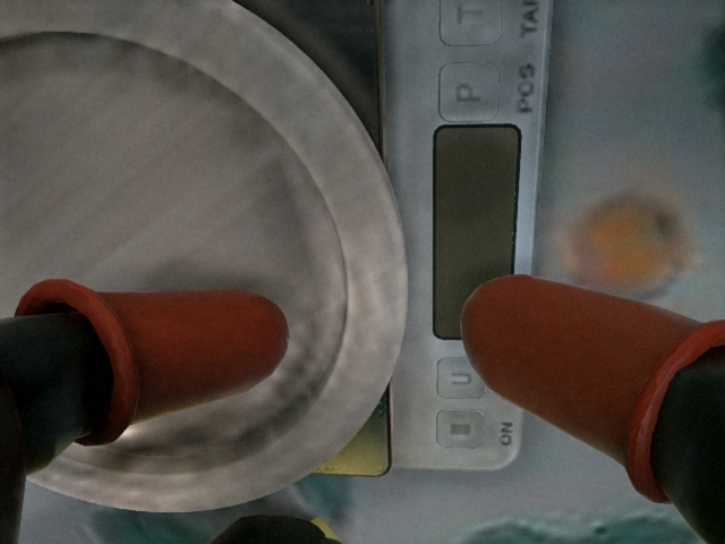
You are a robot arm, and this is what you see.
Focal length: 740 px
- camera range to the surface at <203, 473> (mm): 143
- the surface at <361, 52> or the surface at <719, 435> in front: surface at <719, 435>
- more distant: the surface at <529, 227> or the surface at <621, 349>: surface at <529, 227>
